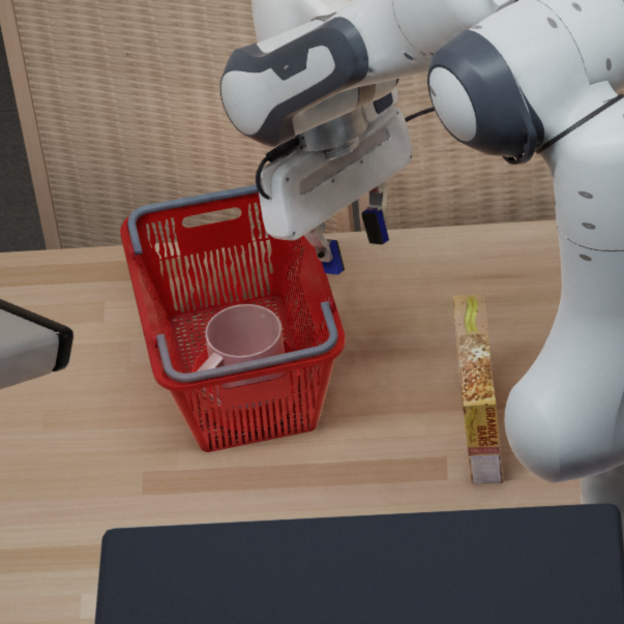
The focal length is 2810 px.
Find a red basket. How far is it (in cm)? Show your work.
Position in the image: (162, 310)
Edge pixels: (211, 192), (268, 439)
Apparent size = √((268 - 211)² + (439 - 192)²) = 253 px
Real size ≈ 28.6 cm
Distance from the camera = focal length · real size / apparent size = 2810 · 28.6 / 253 = 317.7 cm
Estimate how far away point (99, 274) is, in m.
3.203
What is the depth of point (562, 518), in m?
2.067
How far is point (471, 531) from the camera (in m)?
2.063
